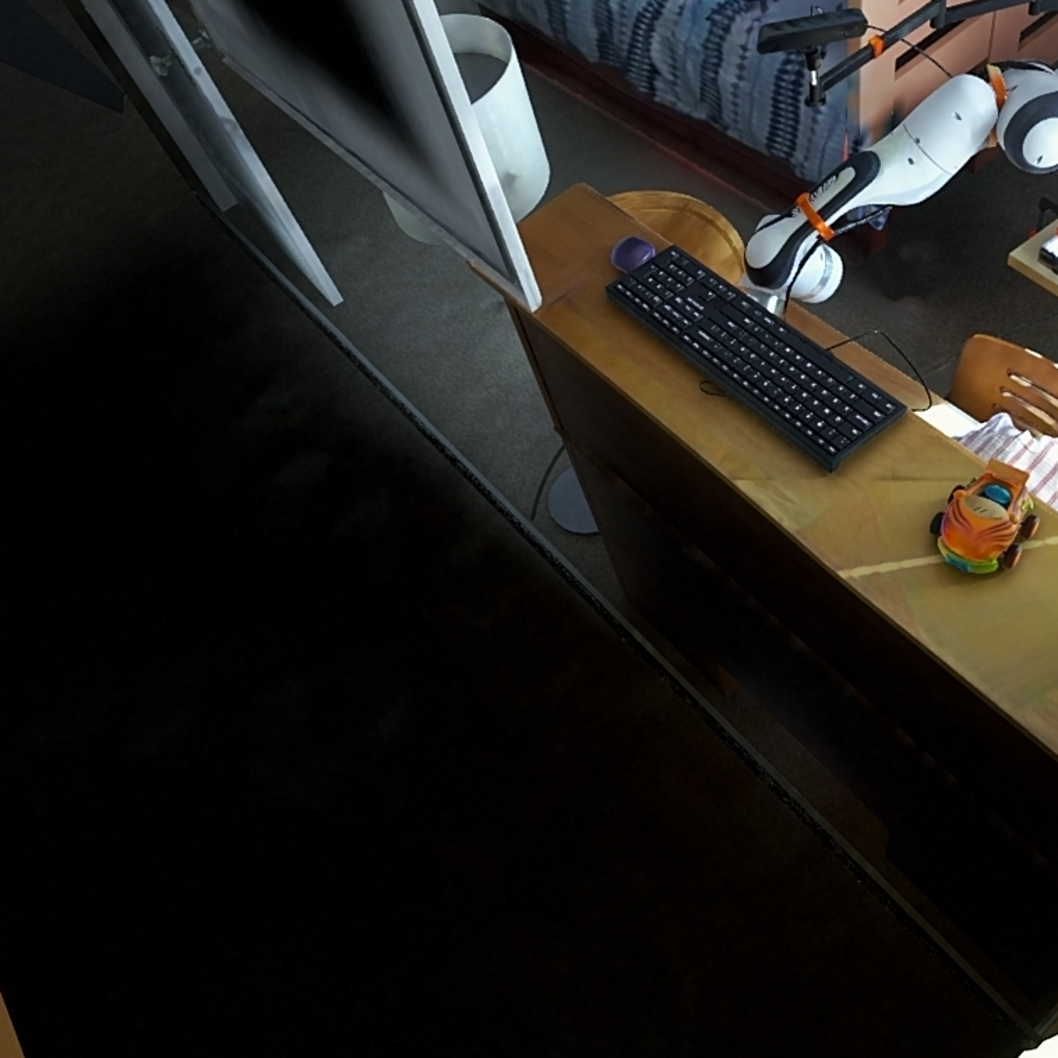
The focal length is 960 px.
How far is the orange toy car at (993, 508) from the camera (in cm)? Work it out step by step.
Actual size ≈ 12.5 cm
Edge pixels: (958, 566), (1018, 467)
Apparent size = √((1018 - 958)² + (566 - 467)²) = 116 px
Depth = focal length × actual size / apparent size = 960 × 12.5 / 116 = 103.4 cm
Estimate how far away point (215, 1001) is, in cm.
211.1
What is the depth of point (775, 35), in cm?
149.5
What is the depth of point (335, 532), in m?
2.733
